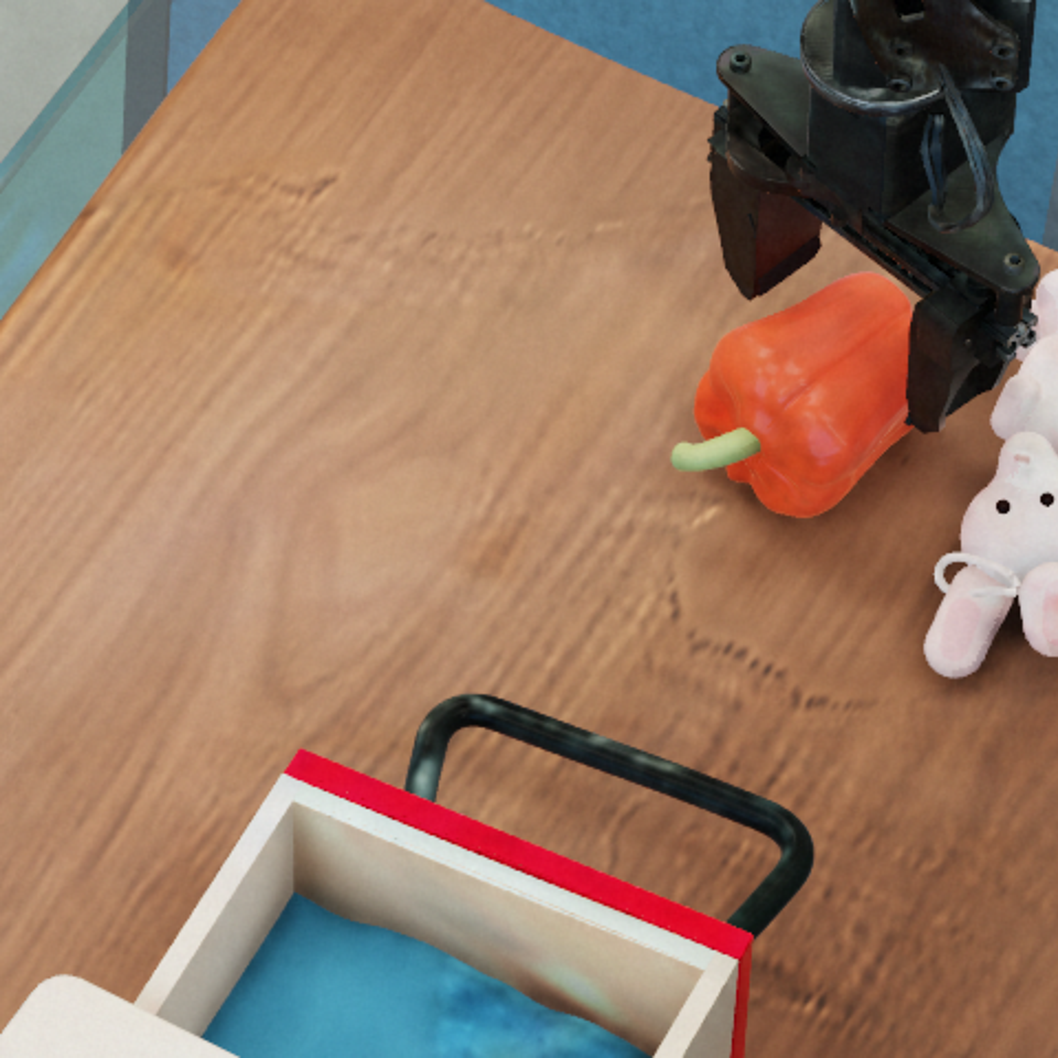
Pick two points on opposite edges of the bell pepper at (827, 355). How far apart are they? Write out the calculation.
Real size: about 6.3 cm
Opposite edges: (763, 504), (863, 273)
Size in the image = sqrt((863 - 763)^2 + (504 - 273)^2) = 252 px
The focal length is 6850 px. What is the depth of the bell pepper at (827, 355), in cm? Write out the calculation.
Depth = focal length * real size / size in the image = 6850 * 6.3 / 252 = 171.2 cm
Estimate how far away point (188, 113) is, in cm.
178.4
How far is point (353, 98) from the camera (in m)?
1.791
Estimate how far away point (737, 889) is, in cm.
164.3
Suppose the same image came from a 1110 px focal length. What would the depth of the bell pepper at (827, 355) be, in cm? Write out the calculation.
Depth = focal length * real size / size in the image = 1110 * 6.3 / 252 = 27.8 cm
